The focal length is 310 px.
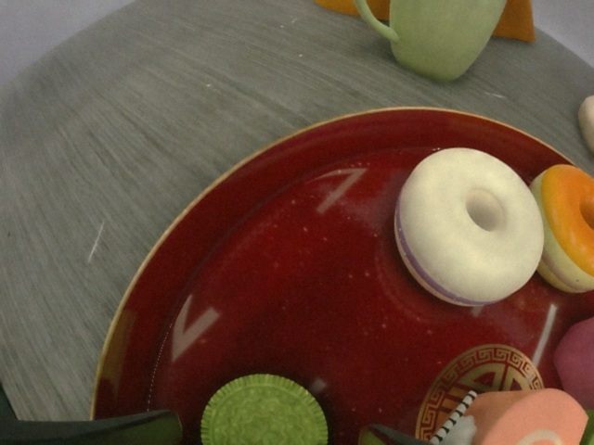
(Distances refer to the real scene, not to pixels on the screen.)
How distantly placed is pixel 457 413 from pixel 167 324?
11.2cm

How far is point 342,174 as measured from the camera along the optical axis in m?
0.15

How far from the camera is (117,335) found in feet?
0.29

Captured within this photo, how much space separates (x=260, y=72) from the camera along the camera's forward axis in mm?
198

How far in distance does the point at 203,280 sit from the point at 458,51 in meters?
0.21

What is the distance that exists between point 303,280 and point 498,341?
9.3 centimetres

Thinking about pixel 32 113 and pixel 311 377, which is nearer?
pixel 311 377

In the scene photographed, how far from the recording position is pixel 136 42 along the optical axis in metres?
0.23

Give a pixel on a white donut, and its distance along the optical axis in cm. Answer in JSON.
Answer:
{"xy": [479, 214], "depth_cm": 12.0}

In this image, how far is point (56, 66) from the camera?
22.8 cm

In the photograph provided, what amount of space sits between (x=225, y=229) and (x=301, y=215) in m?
0.03

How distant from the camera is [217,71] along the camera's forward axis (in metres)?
0.20

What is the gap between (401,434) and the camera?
0.213 feet

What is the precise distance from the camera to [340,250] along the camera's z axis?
130 mm

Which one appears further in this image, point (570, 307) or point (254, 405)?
point (570, 307)

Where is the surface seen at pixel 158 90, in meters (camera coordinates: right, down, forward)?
(-0.099, -0.094, 0.191)

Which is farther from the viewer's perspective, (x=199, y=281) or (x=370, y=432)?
(x=199, y=281)

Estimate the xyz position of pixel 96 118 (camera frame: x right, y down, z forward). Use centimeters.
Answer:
(-14.3, -7.5, 18.0)
